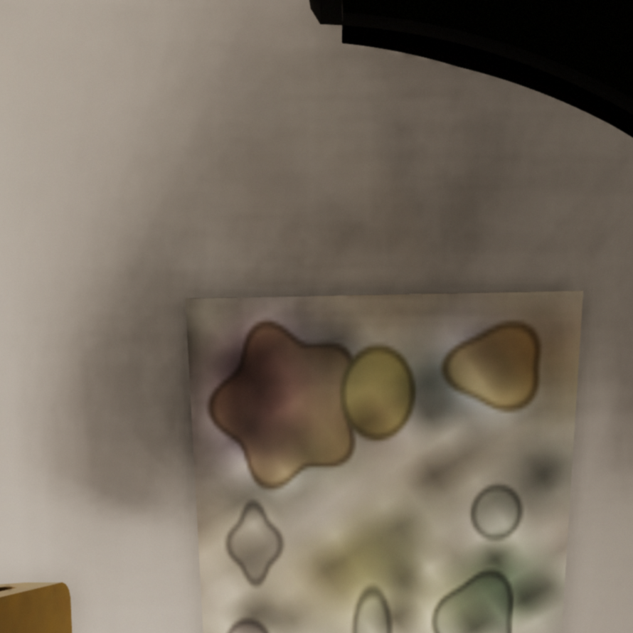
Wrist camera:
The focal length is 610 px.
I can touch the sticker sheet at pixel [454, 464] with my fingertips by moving 16 millimetres to the right, 17 millimetres up and 22 millimetres forward.
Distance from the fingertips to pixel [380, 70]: 88 millimetres.
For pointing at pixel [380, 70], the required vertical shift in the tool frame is up.
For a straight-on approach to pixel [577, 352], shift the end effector 37 millimetres to the right and 38 millimetres up.
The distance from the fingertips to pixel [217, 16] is 99 millimetres.
